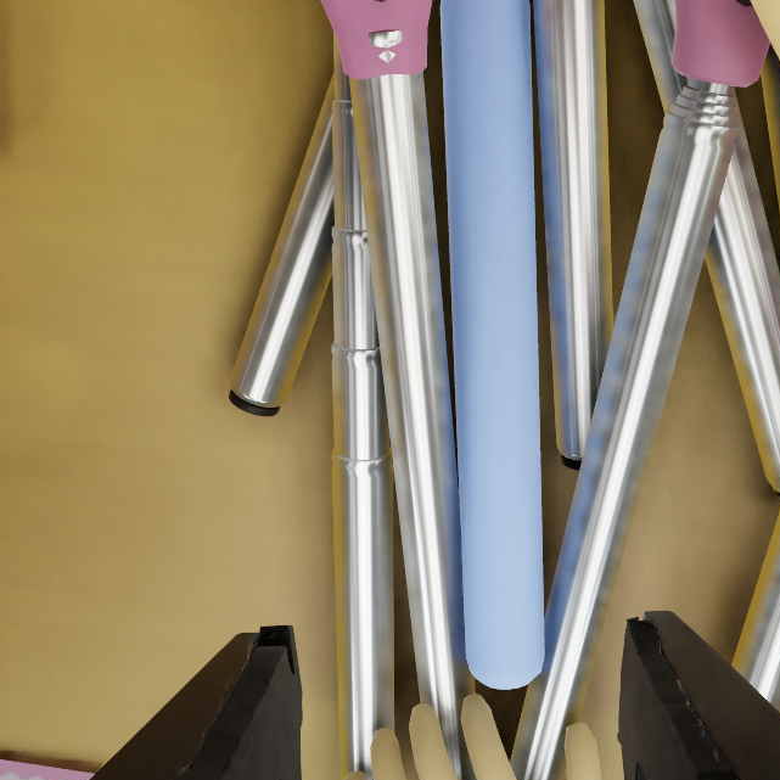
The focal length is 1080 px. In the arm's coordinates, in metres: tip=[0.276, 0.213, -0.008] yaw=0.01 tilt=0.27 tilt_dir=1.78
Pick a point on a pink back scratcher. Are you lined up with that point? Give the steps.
Pink back scratcher: at (705, 135)
Where the gripper would land: (483, 453)
Offset right in the picture ≈ 0.029 m
Offset up in the picture ≈ 0.046 m
Picture right, in the arm's axes = (cos(yaw), sin(yaw)) = (cos(0.01), sin(0.01)) = (1.000, 0.010)
Picture up, in the arm's axes = (-sin(yaw), cos(yaw)) = (-0.010, 1.000)
Move = offset right * picture right + offset up * picture up = 0.029 * (1.000, 0.010) + 0.046 * (-0.010, 1.000) = (0.029, 0.046) m
Target = tip + move = (0.276, 0.213) + (0.029, 0.046) = (0.305, 0.259) m
Length of the move = sqrt(0.029^2 + 0.046^2) = 0.054 m
Lined up (within 0.02 m)? 0.054 >= 0.02, so no
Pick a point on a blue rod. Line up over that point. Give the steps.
Blue rod: at (473, 68)
Where the gripper would land: (483, 453)
Offset right in the picture ≈ 0.000 m
Offset up in the picture ≈ 0.055 m
Picture right, in the arm's axes = (cos(yaw), sin(yaw)) = (cos(0.01), sin(0.01)) = (1.000, 0.010)
Picture up, in the arm's axes = (-sin(yaw), cos(yaw)) = (-0.010, 1.000)
Move = offset right * picture right + offset up * picture up = 0.000 * (1.000, 0.010) + 0.055 * (-0.010, 1.000) = (-0.001, 0.055) m
Target = tip + move = (0.276, 0.213) + (-0.001, 0.055) = (0.275, 0.268) m
Length of the move = sqrt((-0.001)^2 + 0.055^2) = 0.055 m
Already lined up (within 0.02 m)? 0.055 >= 0.02, so no
